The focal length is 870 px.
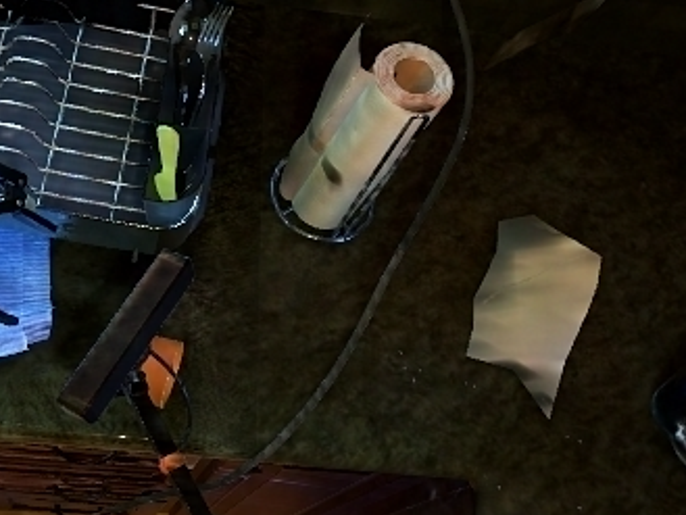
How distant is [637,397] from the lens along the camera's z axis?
1.14 meters

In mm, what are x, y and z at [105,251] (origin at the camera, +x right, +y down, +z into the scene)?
(-284, -8, 1009)

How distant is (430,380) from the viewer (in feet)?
3.50

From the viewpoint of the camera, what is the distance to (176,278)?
2.524 ft

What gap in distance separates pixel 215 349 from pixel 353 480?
0.31 m

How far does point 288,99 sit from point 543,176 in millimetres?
354

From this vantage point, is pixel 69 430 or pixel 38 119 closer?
pixel 69 430

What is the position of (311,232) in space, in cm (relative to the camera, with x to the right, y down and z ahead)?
(-4.2, -3.0, 110.0)

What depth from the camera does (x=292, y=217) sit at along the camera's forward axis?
3.612 feet

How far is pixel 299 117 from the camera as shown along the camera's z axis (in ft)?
3.82

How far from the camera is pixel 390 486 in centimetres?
121.6

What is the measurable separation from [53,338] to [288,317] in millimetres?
280

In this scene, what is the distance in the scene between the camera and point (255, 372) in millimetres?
1005

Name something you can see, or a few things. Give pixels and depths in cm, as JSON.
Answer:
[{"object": "beige sheet", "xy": [541, 301], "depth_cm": 113.4}, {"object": "paper towel roll", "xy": [317, 169], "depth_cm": 101.3}]

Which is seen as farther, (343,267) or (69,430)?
(343,267)

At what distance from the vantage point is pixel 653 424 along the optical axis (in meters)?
1.13

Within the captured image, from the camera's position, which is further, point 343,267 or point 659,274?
point 659,274

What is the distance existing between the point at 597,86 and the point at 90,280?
77.0 cm
